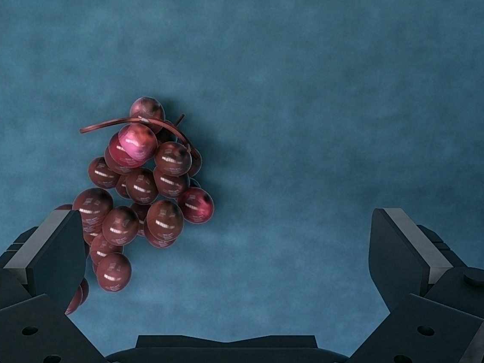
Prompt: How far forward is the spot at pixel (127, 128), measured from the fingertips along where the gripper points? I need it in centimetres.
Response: 10.3 centimetres

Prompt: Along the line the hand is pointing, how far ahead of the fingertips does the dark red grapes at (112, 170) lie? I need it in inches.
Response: 4.9 inches

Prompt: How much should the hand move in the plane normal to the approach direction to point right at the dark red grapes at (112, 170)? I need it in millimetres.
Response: Left: 64 millimetres, down: 21 millimetres

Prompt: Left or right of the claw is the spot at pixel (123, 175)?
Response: Left

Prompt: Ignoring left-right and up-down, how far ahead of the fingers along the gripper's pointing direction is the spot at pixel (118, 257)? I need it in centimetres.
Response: 9.1 centimetres

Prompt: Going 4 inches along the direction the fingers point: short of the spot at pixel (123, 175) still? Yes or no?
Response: Yes

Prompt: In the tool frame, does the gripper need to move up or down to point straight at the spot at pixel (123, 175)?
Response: Down

